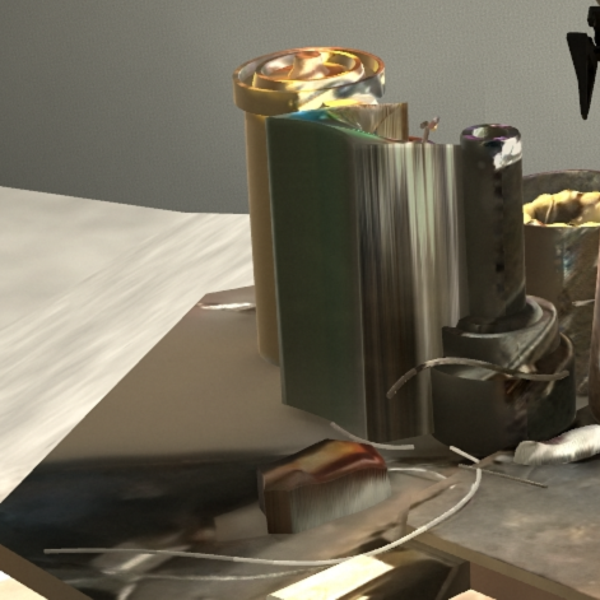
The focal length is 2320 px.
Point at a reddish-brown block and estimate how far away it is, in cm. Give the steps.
Pixel: (325, 474)
Opposite edges: (258, 505), (384, 460)
Apparent size = sqrt((384 - 258)**2 + (505 - 460)**2) = 134 px
Physical size ~ 12.7 cm
Depth = focal length * physical size / apparent size = 2320 * 12.7 / 134 = 219.9 cm
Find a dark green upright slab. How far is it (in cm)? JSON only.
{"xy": [350, 329], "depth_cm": 227.1}
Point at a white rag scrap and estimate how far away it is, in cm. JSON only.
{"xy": [549, 452], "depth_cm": 221.3}
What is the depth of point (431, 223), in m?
2.230
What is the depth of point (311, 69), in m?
2.400
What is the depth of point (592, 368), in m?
2.269
